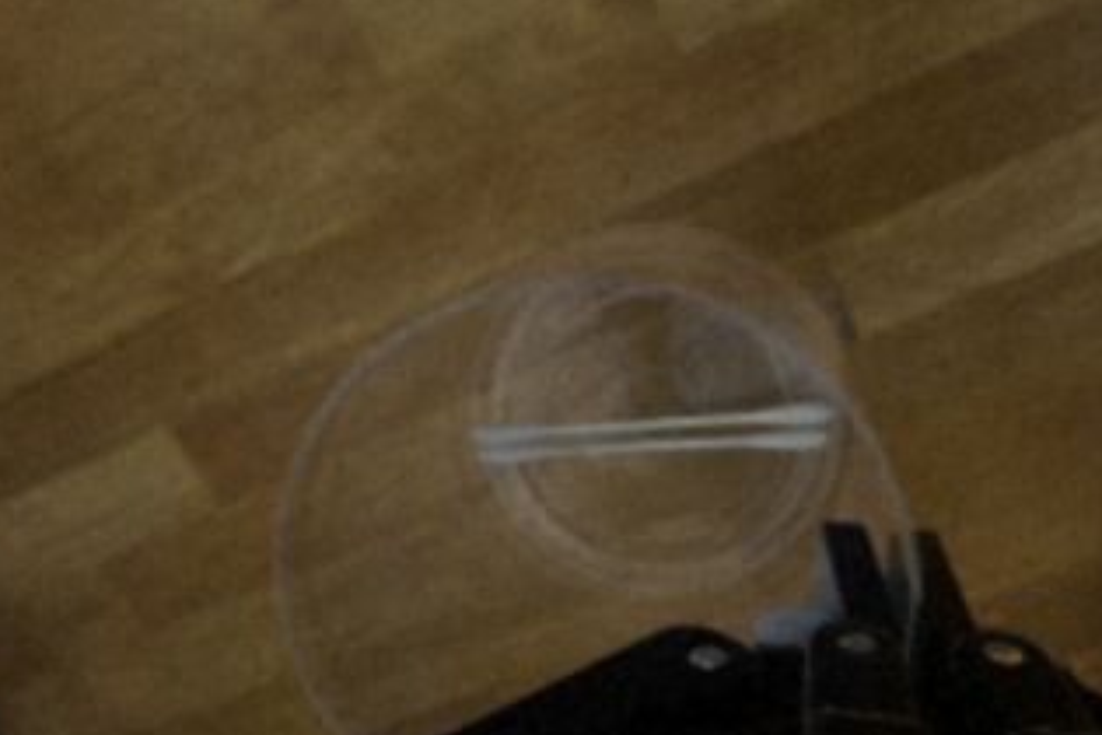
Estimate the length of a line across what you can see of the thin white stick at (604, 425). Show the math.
Real size ≈ 7.8 cm
Opposite edges: (469, 434), (831, 412)
Size in pixels = √((831 − 469)² + (434 − 412)²) = 363 px
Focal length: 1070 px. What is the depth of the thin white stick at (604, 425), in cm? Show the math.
Depth = focal length × real size / size in pixels = 1070 × 7.8 / 363 = 23.0 cm
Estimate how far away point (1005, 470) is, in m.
0.28
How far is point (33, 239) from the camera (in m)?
0.28
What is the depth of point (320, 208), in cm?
27.1
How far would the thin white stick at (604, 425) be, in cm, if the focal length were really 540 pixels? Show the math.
Depth = focal length × real size / size in pixels = 540 × 7.8 / 363 = 11.6 cm
